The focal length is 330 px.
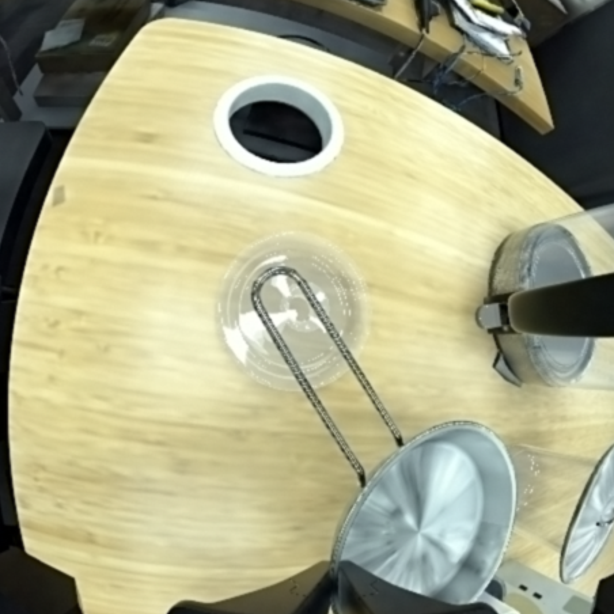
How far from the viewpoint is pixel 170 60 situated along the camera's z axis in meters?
0.19

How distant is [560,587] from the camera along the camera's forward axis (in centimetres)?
16.4

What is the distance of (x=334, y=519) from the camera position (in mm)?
190

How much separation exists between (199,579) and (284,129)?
1.10 meters

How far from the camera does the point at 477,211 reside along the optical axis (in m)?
0.26

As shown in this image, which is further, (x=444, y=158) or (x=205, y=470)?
(x=444, y=158)

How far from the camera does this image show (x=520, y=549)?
24.4cm

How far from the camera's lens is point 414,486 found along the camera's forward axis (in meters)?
0.14

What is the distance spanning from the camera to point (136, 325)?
171mm

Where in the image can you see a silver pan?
(395, 520)

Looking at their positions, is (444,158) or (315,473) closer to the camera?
(315,473)

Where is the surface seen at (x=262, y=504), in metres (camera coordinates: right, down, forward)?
(-0.030, 0.121, 0.179)

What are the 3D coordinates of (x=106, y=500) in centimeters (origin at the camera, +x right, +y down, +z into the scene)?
(-12.4, 11.1, 15.0)

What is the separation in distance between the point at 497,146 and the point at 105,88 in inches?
14.35

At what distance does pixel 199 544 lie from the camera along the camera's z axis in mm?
163

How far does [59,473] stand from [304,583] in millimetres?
166

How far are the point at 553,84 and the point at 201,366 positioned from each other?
6.353 feet

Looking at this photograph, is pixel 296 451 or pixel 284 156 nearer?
pixel 296 451
